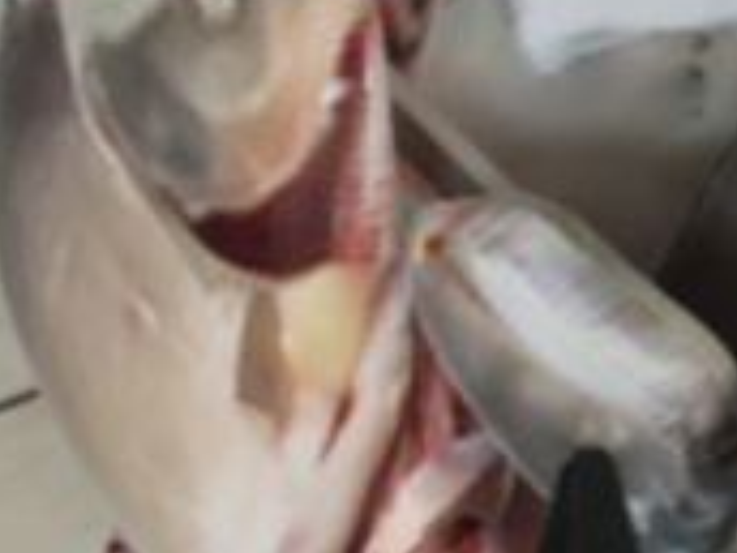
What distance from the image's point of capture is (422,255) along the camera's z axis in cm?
35.9

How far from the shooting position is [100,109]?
378 mm

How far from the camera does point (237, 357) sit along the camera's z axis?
370 millimetres

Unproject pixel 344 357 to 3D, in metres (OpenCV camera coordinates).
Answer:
(-0.006, 0.023, 0.357)

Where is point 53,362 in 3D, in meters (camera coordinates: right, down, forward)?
(-0.109, 0.029, 0.466)

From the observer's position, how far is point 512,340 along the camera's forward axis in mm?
337

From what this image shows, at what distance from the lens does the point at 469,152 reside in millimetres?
400

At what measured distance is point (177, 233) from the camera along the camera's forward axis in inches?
14.54

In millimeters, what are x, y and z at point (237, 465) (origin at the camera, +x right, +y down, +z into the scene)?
(-37, 56, 388)

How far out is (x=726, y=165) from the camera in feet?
1.514

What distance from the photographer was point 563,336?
323 mm

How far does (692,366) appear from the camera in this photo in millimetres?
313
